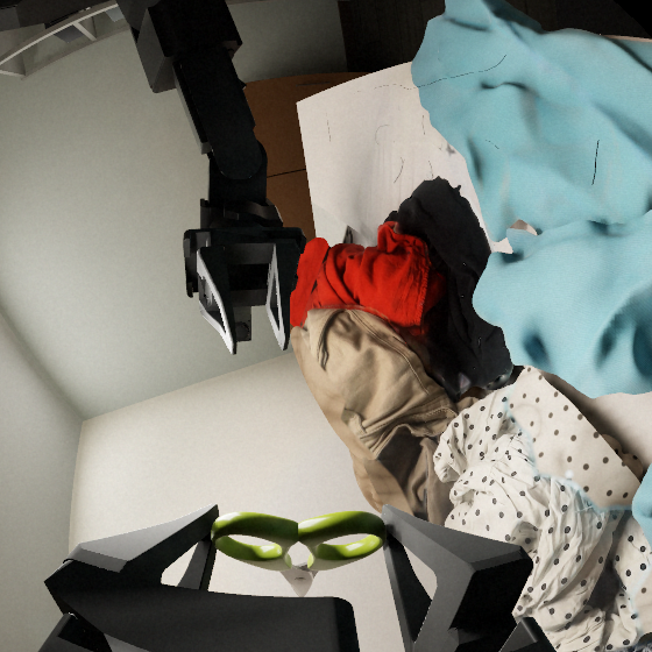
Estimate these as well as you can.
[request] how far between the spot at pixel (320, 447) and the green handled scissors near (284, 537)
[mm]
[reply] around 1846 mm
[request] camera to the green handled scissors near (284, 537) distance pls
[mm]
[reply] around 103 mm
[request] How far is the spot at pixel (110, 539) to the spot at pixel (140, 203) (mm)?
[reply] around 1903 mm
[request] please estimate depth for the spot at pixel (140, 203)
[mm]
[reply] around 1525 mm
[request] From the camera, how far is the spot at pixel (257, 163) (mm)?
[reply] around 287 mm
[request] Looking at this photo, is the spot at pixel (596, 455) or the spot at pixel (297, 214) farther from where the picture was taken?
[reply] the spot at pixel (297, 214)
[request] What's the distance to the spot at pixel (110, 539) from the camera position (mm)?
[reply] around 61 mm
